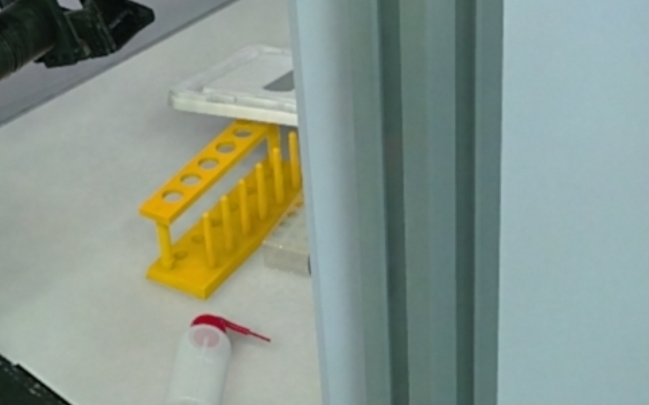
Give the depth of the yellow test tube rack seen at x=251, y=225 relative to the camera. Answer: 2.0 meters
Of the white wash bottle seen at x=198, y=385 and the flat white bin lid seen at x=245, y=74, which lies nearer to the camera? Answer: The white wash bottle
From where this photo was taken, how far away is the surface at x=171, y=191? Answer: 1.9 meters
How far from the camera would you say the surface at x=45, y=215 is? Answer: 2.0 meters
So how far away from us is the surface at x=43, y=191 in this picture? Answer: 2.1 meters
Depth estimate for the surface at x=240, y=233, please. Answer: 2.0 meters
The surface at x=50, y=374 — depth? Answer: 1.8 meters
How much distance separates the camera from the surface at x=214, y=210? Answer: 2.0 meters
